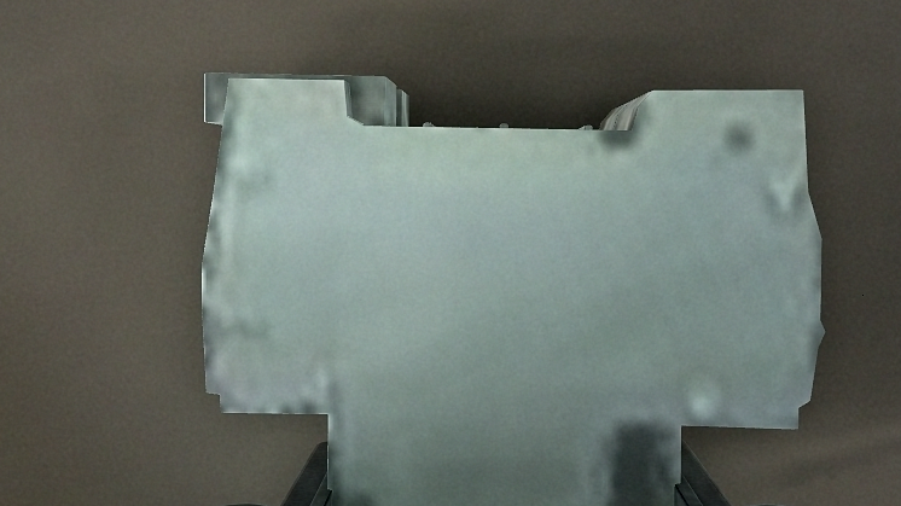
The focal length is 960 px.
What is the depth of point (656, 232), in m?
0.122
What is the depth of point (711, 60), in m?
0.162
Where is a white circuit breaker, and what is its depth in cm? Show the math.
Pixel: (506, 325)
Endpoints: (203, 323), (824, 331)
Size in the image = √((824 - 203)² + (331 - 323)²) = 621 px
Real size ≈ 7.9 cm
Depth = focal length · real size / size in the image = 960 · 7.9 / 621 = 12.2 cm
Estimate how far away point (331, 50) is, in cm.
16.3
